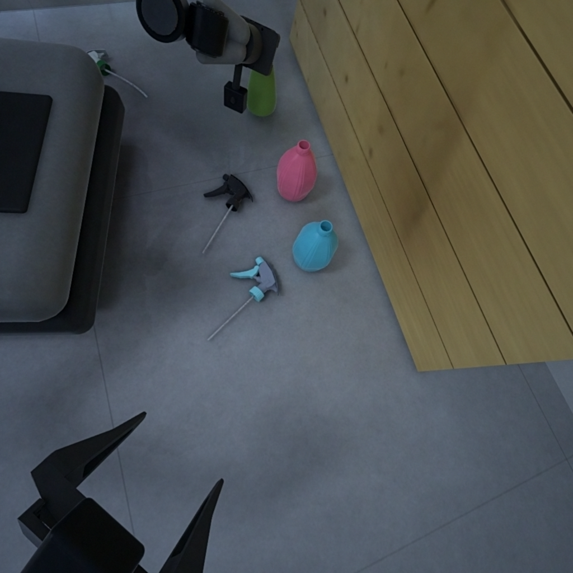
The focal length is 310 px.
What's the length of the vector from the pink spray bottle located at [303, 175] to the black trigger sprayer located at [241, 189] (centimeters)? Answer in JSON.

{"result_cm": 14.5}

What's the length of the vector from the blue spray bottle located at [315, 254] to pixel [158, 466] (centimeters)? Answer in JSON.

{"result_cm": 45.9}

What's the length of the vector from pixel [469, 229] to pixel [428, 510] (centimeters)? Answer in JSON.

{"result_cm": 50.4}

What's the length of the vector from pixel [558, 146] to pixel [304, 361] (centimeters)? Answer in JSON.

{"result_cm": 48.1}

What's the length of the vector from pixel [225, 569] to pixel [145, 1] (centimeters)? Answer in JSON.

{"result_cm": 84.1}

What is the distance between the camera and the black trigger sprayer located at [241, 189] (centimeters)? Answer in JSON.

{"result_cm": 67.7}

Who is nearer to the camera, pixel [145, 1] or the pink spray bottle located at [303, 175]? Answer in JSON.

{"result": "pixel [145, 1]"}

